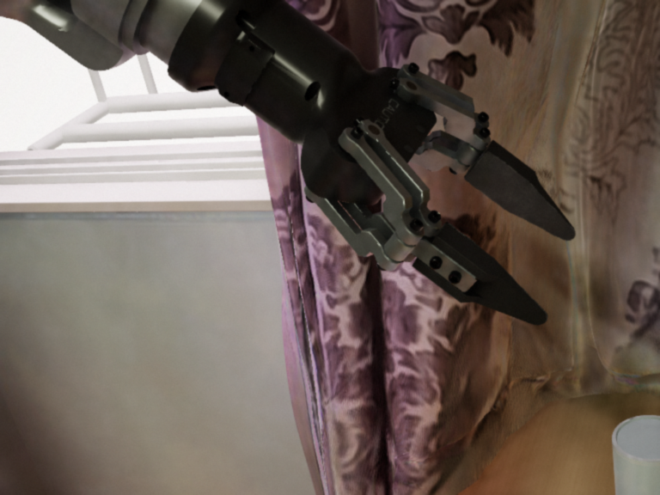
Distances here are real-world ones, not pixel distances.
d(the point at 293,383, the point at 241,35):
49.3 centimetres.
3D dist the point at 43,472 to the point at 335,179:
105.9 centimetres.
measured depth of the point at 293,383:
84.1 centimetres.
measured depth of the point at 249,353:
102.5 centimetres.
the point at 182,467 camera depth:
117.4 centimetres.
distance from the point at 182,467 to the point at 180,235:
35.2 centimetres.
camera-to-point at 241,35 distance:
39.7 centimetres.
the point at 335,179 depth (from camera):
38.8 centimetres.
